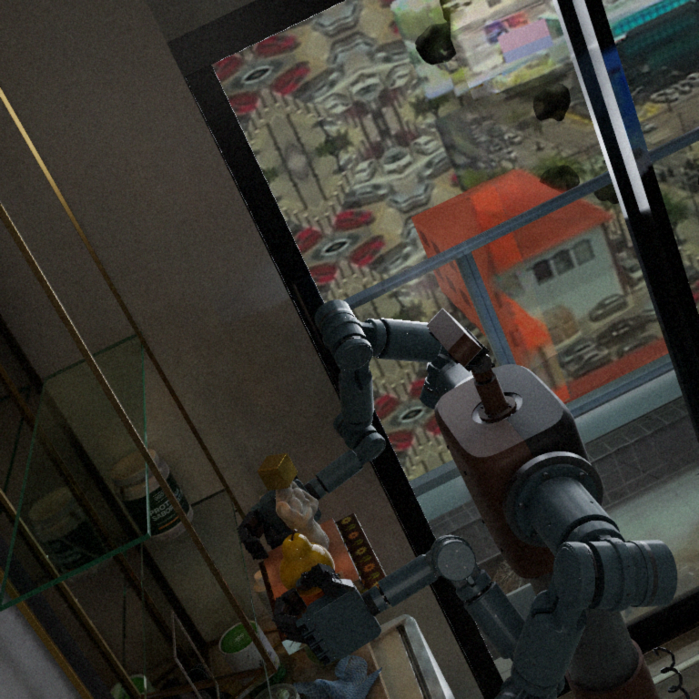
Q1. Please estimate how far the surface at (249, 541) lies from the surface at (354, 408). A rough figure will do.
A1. 1 ft

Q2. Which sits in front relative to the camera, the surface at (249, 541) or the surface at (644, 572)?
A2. the surface at (644, 572)

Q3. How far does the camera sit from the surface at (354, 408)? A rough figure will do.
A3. 7 ft

